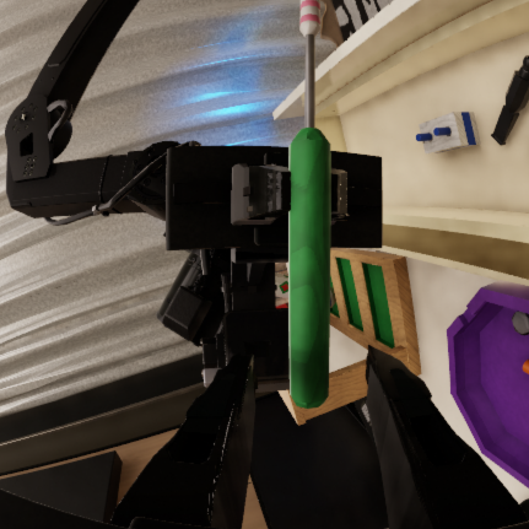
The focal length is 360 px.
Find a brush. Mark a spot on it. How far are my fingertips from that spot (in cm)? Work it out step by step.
Where the fingertips would meet: at (311, 352), depth ≈ 11.1 cm
Brush: at (302, 274), depth ≈ 10.4 cm
Forward = object depth - fingertip depth = 10.4 - 11.1 = -0.7 cm
Right of the fingertips ≈ -0.3 cm
Down from the fingertips ≈ -2.4 cm
Total distance = sqrt(forward^2 + right^2 + down^2) = sqrt((-0.7)^2 + (-0.3)^2 + (-2.4)^2) = 2.5 cm
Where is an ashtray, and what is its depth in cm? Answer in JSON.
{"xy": [489, 399], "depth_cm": 25.6}
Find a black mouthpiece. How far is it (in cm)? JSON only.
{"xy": [513, 102], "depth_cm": 24.3}
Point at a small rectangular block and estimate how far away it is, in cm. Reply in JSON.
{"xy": [465, 134], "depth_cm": 31.2}
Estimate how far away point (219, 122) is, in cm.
99.2
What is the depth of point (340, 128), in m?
0.59
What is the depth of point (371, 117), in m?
0.49
